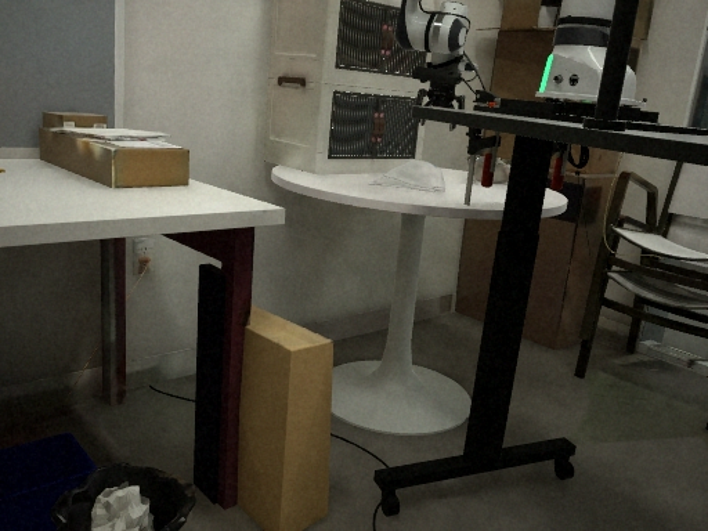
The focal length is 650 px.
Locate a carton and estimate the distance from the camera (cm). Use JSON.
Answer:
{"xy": [273, 445], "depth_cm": 143.3}

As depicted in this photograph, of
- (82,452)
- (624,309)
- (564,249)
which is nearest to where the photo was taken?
(82,452)

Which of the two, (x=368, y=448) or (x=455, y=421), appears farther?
(x=455, y=421)

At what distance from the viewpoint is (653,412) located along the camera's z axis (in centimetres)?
228.1

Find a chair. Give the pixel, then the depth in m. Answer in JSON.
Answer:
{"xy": [667, 300], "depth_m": 2.263}

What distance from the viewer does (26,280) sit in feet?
5.94

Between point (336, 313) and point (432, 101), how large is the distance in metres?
1.06

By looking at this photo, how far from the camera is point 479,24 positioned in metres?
2.74

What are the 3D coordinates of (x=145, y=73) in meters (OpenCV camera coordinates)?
(-0.606, -0.557, 1.879)

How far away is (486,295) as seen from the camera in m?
2.99

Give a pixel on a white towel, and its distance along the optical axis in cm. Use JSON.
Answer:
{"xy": [423, 180], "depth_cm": 184.9}

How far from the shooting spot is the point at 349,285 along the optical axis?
2.64 metres

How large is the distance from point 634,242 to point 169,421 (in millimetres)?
1661

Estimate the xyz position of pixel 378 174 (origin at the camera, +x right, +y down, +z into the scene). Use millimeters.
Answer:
(78, -294, 2093)

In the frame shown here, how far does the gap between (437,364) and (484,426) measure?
88.0 cm

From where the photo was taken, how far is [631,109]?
4.083ft

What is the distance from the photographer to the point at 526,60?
2.73 meters

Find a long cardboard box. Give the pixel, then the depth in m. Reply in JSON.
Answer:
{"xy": [141, 163], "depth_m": 1.400}

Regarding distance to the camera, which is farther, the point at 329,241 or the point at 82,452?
the point at 329,241

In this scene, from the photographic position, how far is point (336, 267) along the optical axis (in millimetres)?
2569

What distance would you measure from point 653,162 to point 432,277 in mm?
1056
